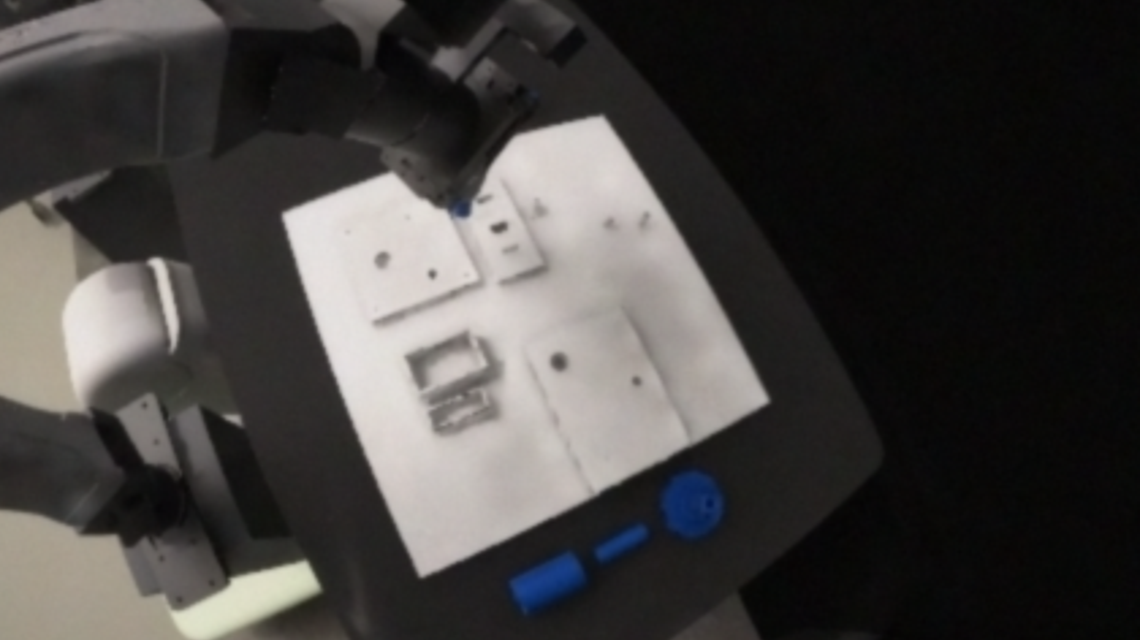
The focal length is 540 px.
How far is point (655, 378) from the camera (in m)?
0.492
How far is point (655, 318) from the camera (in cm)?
52.3
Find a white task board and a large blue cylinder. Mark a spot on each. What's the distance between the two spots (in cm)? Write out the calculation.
White task board: pixel (527, 410), depth ≈ 47.9 cm
Large blue cylinder: pixel (533, 592), depth ≈ 41.6 cm
Gap across the image ≈ 14.7 cm
Depth gap = 47.9 − 41.6 = 6.3 cm
Distance = √(gap across the image² + depth gap²) = √(14.7² + 6.3²) = 16.0 cm
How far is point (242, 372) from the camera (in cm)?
45.0
